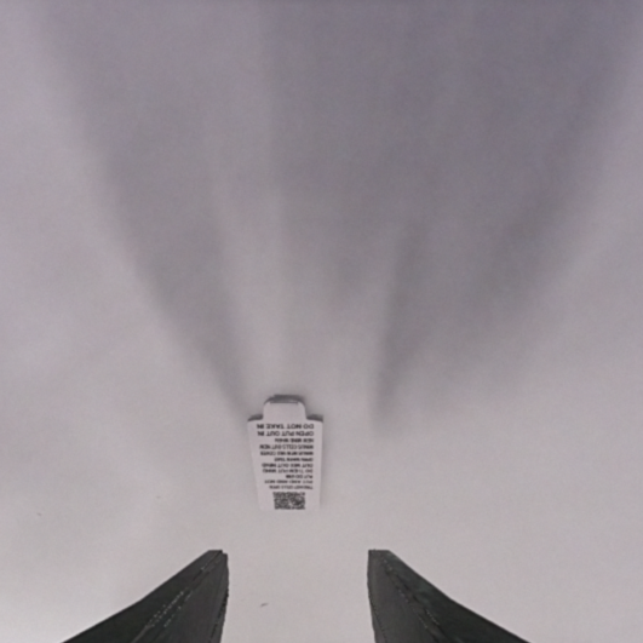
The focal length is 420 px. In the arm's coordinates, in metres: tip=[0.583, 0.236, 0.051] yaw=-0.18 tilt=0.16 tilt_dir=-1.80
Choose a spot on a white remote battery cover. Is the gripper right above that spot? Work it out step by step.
White remote battery cover: pixel (297, 449)
Going straight down, the gripper lands at: (300, 426)
Error right in the picture ~ -0.001 m
Error up in the picture ~ -0.012 m
Picture right, in the arm's axes = (cos(yaw), sin(yaw)) = (cos(-0.18), sin(-0.18)) = (0.984, -0.179)
Picture up, in the arm's axes = (-sin(yaw), cos(yaw)) = (0.179, 0.984)
Move = error right * picture right + error up * picture up = -0.001 * (0.984, -0.179) + (-0.012) * (0.179, 0.984) = (-0.003, -0.012) m
New position = tip + move = (0.583, 0.236) + (-0.003, -0.012) = (0.580, 0.224) m
Length of the move = sqrt((-0.003)**2 + (-0.012)**2) = 0.012 m
Lined up (within 0.02 m)? 0.012 < 0.02, so yes
